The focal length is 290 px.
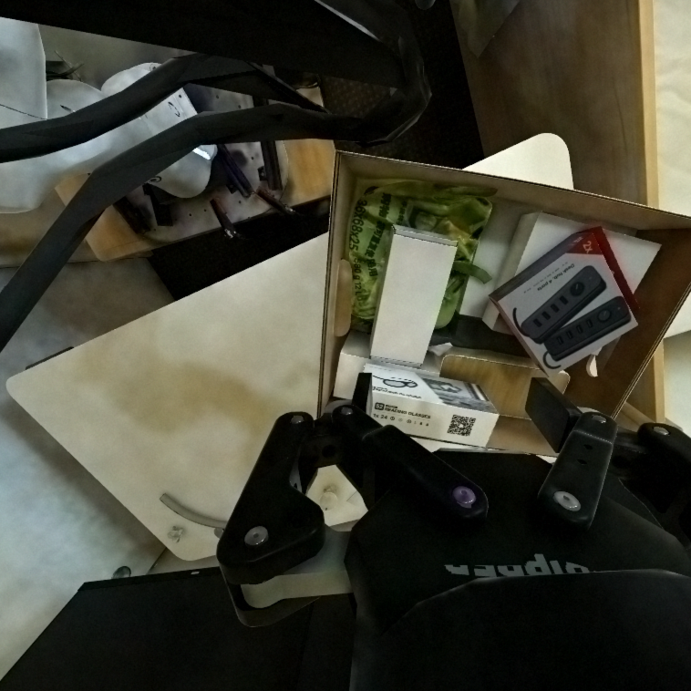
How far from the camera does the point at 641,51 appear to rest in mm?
350

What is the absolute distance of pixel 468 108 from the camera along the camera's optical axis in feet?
3.874

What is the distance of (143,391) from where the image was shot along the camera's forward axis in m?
0.783

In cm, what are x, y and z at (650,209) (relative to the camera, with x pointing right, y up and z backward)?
(30.3, 13.0, -24.0)

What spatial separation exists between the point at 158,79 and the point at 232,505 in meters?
1.004

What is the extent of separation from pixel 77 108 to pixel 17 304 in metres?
0.603

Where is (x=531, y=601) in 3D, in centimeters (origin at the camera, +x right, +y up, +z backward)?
(2.4, -3.2, -3.0)

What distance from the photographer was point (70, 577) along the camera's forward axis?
939 millimetres

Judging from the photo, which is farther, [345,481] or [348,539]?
[345,481]

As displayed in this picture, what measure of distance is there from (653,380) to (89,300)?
1837 millimetres

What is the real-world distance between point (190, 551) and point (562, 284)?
126.1 centimetres

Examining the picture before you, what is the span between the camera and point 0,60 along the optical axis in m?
0.376

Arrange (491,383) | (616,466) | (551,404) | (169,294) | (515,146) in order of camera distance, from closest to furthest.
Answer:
(616,466) < (551,404) < (491,383) < (515,146) < (169,294)

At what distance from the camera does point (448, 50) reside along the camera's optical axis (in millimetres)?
1144

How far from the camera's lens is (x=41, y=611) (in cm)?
86.7

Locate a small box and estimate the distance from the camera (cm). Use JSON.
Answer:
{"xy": [407, 304], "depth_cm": 35.8}

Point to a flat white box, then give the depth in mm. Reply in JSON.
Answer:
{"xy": [544, 230], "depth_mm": 303}

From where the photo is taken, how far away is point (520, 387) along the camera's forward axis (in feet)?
1.350

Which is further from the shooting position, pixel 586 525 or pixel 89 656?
pixel 89 656
